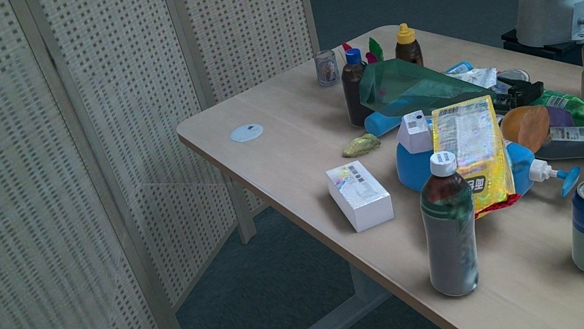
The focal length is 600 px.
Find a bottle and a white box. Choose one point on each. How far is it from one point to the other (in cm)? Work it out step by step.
Bottle: at (460, 273), depth ≈ 77.6 cm
White box: at (364, 202), depth ≈ 94.5 cm
Difference in the image plane ≈ 13.1 cm
Depth difference = 94.5 - 77.6 = 16.9 cm
Distance = √(difference in the image plane² + depth difference²) = √(13.1² + 16.9²) = 21.4 cm
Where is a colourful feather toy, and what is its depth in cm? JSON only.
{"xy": [374, 56], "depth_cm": 118.1}
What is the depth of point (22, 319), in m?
1.33
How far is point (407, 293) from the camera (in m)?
0.83
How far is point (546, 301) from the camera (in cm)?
76.5
